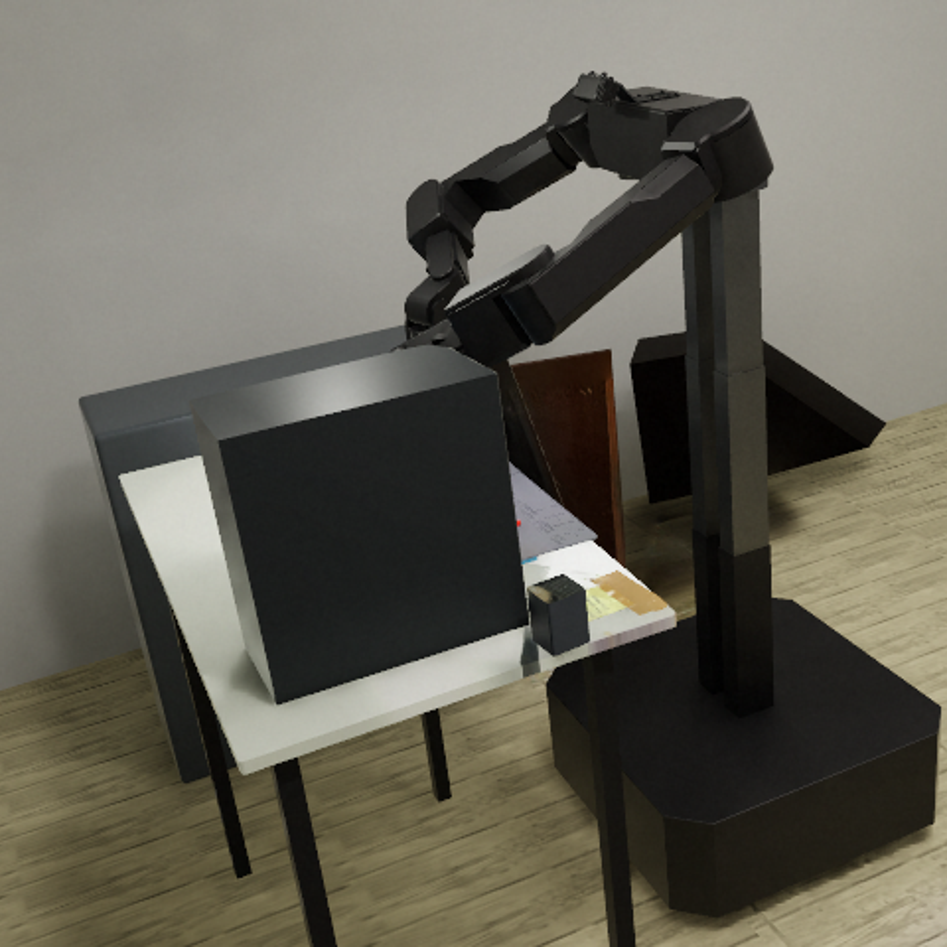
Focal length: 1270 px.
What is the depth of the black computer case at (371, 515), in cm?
161.0
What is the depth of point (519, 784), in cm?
270.6
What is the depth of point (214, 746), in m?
2.393
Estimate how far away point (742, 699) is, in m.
2.420
